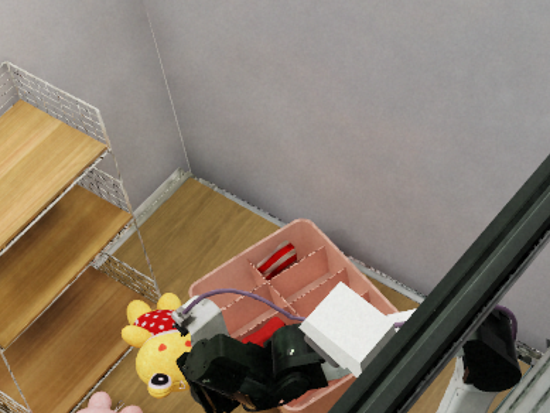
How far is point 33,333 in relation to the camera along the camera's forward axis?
2.744 meters

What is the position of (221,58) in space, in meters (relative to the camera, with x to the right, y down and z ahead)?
(-0.085, -0.235, 2.655)

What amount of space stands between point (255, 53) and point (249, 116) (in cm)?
17.8

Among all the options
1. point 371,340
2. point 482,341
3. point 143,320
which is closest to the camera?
point 371,340

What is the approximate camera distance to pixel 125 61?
107.00 inches

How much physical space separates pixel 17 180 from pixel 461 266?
1.075 meters

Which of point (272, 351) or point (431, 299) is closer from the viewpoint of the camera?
point (431, 299)

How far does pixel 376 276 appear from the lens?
2758 mm

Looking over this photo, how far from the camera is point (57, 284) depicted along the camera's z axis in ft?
8.178

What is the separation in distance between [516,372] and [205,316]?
0.414 meters

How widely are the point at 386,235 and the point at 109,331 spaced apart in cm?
47.7

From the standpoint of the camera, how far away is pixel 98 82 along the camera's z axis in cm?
268.5

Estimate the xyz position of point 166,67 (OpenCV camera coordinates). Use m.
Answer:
(-0.182, -0.233, 2.795)

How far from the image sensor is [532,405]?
2548mm

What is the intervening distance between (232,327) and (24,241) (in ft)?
1.220

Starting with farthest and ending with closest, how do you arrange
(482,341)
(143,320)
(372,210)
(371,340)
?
(372,210) → (143,320) → (482,341) → (371,340)

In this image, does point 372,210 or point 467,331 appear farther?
point 372,210

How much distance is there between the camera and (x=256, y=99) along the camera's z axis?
267.4 cm

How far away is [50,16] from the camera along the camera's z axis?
252.0 cm

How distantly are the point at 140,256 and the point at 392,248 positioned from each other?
43.3 centimetres

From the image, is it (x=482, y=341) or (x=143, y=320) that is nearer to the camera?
(x=482, y=341)

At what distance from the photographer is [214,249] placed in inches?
111.22

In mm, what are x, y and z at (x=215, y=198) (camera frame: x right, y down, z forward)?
(-103, -13, 2897)
